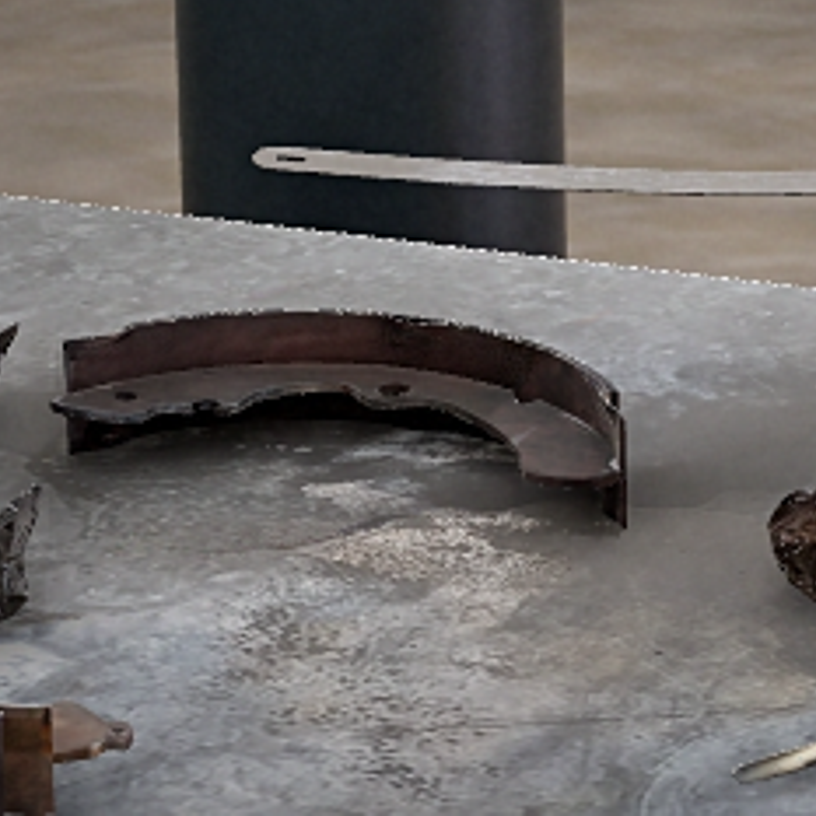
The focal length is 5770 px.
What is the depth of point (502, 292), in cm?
205.4
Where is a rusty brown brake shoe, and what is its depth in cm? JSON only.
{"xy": [397, 386], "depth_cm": 190.9}
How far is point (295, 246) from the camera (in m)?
2.100
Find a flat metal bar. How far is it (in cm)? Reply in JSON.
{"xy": [411, 166], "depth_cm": 193.6}
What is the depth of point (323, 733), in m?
1.691
